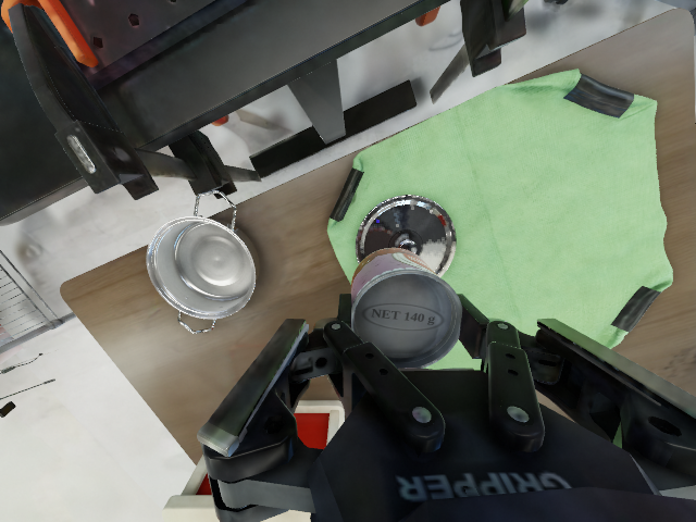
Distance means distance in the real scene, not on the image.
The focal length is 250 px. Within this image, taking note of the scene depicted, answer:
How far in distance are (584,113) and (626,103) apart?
0.027 meters

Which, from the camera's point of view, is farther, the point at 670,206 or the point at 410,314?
the point at 670,206

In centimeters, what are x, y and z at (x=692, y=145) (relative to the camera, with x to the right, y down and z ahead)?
(30.2, -10.2, 22.1)

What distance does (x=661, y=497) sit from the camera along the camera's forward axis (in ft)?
0.116

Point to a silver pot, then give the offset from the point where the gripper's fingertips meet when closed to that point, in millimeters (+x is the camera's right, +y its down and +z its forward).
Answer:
(209, 253), offset (-174, -35, 87)

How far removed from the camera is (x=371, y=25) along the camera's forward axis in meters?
0.147

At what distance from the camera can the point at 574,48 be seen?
0.781 meters

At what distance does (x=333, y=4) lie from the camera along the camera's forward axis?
0.144 meters

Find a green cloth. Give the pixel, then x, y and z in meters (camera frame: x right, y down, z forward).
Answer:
(552, 236), at (0.199, -0.024, 0.244)

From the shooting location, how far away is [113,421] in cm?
127.1

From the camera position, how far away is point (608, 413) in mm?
92

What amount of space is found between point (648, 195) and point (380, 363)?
318 millimetres

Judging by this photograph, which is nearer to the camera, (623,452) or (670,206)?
(623,452)

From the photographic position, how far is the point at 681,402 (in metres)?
0.070

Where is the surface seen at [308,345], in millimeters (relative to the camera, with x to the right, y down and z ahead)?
(-18, 38, 112)

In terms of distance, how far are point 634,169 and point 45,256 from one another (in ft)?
5.547

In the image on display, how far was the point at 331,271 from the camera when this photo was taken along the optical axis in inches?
10.23

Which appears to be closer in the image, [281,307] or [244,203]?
[244,203]

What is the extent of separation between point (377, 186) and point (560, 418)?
7.89 inches
